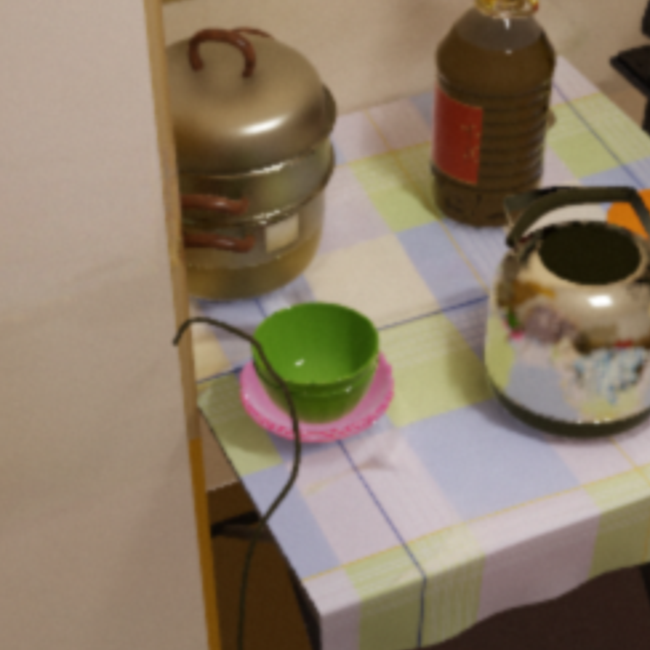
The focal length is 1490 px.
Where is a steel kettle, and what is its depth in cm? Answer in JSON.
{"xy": [595, 339], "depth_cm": 165.9}
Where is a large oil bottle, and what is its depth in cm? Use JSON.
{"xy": [483, 94], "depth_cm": 191.2}
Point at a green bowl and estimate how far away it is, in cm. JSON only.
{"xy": [313, 355], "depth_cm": 181.8}
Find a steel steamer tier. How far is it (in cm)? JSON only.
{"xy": [235, 195], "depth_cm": 182.6}
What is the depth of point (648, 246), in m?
1.73
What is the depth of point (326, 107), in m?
1.92
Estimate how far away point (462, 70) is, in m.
1.91
